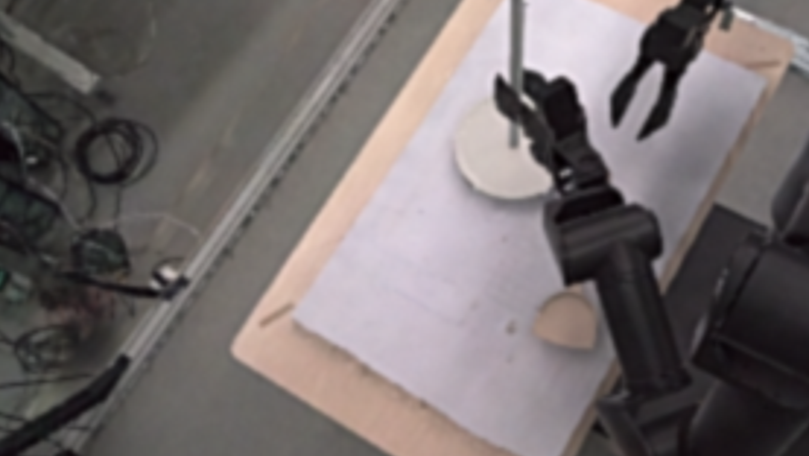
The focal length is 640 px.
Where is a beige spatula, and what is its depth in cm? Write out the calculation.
Pixel: (570, 305)
Edge pixels: (538, 315), (595, 315)
Apparent size = 595 - 538 = 57 px
True size ≈ 9.4 cm
Depth = focal length · true size / apparent size = 640 · 9.4 / 57 = 105.5 cm
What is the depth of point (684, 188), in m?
1.10
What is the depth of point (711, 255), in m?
1.40
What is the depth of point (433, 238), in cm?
111.0
